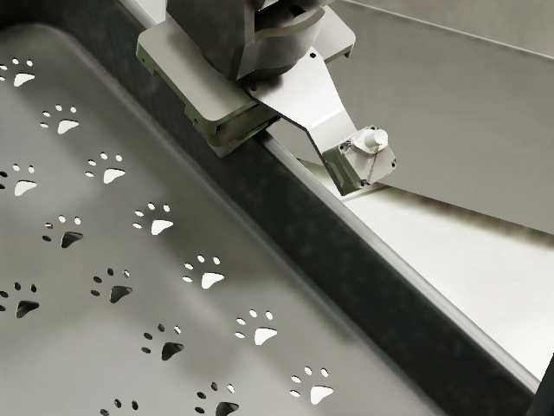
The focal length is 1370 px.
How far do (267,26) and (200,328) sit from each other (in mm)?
195

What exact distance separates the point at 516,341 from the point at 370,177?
0.55 meters

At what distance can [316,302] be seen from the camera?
78.8 cm

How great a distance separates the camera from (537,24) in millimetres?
1088

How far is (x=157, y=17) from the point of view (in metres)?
1.19

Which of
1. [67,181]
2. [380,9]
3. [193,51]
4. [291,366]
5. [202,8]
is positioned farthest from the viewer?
[380,9]

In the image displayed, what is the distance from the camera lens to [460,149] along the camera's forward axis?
1178 millimetres

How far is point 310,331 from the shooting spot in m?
0.78

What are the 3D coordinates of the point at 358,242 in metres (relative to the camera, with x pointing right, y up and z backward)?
(0.043, -0.018, -0.717)

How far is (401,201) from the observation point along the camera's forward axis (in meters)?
1.27

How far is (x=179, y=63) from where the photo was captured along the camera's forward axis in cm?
70.0

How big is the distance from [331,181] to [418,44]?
0.22 metres

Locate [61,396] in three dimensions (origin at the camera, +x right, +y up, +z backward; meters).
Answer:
(-0.116, -0.102, -0.737)

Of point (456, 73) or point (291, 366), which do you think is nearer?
point (291, 366)

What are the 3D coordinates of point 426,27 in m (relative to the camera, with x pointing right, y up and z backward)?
(0.118, 0.143, -1.082)

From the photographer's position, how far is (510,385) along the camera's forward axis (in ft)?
2.21

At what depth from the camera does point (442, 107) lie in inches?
45.11

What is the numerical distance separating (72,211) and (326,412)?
19.6 centimetres

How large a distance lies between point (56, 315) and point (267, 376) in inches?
4.87

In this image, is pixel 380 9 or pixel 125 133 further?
pixel 380 9

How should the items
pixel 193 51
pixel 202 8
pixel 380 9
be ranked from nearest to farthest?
pixel 202 8 → pixel 193 51 → pixel 380 9

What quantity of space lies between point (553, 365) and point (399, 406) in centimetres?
23.4
